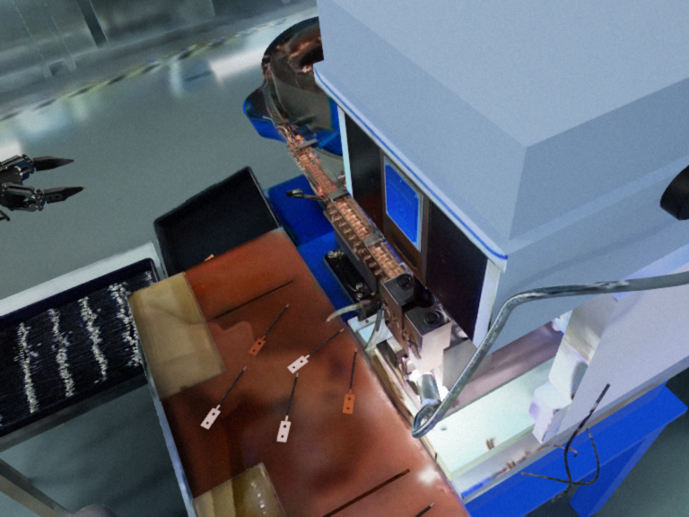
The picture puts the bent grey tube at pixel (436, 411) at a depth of 0.460m.
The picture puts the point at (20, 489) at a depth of 1.215m.
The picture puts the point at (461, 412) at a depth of 0.714m.
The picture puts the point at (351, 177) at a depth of 0.607m.
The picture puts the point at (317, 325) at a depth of 0.870m.
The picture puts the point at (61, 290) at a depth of 1.333m.
